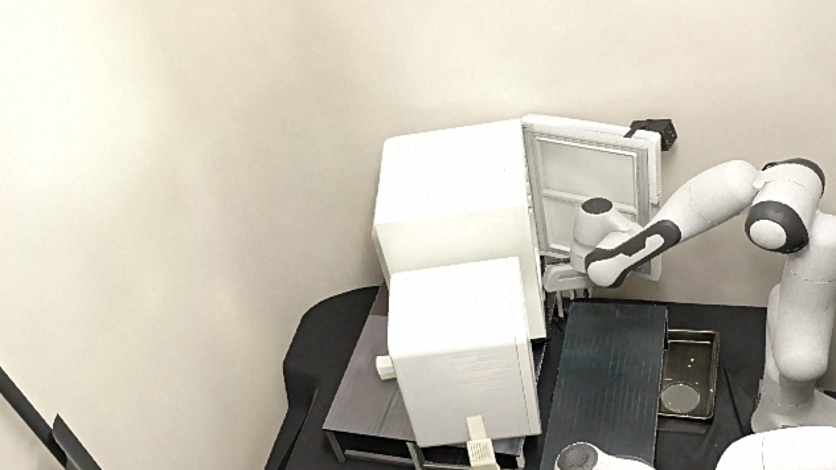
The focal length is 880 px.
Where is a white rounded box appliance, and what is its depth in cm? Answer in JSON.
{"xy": [463, 326], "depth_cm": 183.3}
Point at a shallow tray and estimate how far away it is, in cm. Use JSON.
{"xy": [687, 347], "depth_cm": 235.6}
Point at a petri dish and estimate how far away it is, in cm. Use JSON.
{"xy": [687, 393], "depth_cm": 224.8}
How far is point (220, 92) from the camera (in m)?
2.20
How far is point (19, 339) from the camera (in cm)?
158.8
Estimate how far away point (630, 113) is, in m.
2.08
